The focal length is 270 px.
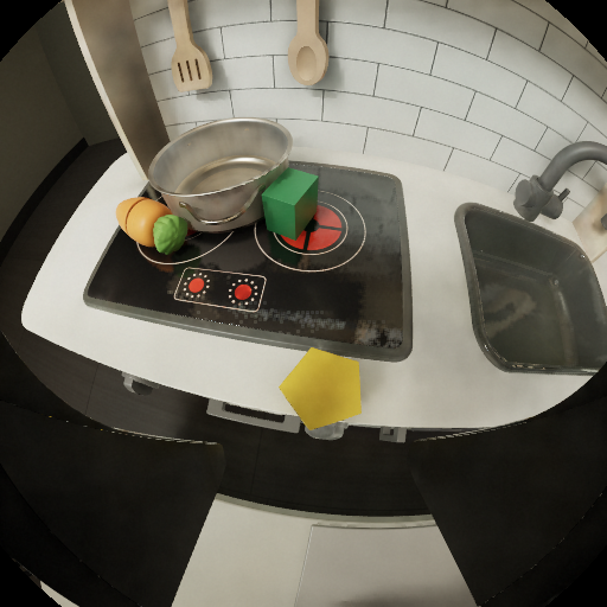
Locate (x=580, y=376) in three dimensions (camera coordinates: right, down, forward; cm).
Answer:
(26.4, 7.0, 14.9)

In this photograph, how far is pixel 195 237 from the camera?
0.679 ft

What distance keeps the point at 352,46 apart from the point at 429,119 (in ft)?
0.350

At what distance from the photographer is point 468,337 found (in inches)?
6.74

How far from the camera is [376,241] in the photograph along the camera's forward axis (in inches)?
8.03

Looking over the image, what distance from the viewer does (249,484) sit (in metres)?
0.573

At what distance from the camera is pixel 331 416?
0.374 ft

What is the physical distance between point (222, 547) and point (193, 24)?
0.532m

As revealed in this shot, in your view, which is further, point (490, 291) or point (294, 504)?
point (294, 504)

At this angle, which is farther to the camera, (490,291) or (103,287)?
(490,291)

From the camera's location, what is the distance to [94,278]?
0.628 ft

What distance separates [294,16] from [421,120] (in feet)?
0.531

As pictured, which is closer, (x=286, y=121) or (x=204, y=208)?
(x=204, y=208)

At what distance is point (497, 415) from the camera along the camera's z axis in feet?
0.474

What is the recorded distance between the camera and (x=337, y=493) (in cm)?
56.3

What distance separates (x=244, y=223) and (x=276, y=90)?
15.5cm

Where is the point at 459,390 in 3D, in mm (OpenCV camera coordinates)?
(106, 59, 154)
